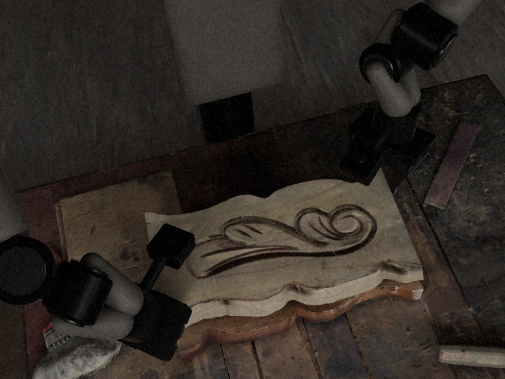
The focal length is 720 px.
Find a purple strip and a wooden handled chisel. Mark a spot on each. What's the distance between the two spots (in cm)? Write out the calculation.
Purple strip: pixel (463, 132), depth ~ 111.9 cm
Wooden handled chisel: pixel (451, 353), depth ~ 88.0 cm
Gap across the image ~ 30.2 cm
Depth gap = 111.9 - 88.0 = 23.9 cm
Total distance = sqrt(gap across the image**2 + depth gap**2) = sqrt(30.2**2 + 23.9**2) = 38.5 cm
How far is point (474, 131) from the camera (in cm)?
111.9
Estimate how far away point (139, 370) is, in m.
0.924
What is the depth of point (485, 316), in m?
0.935
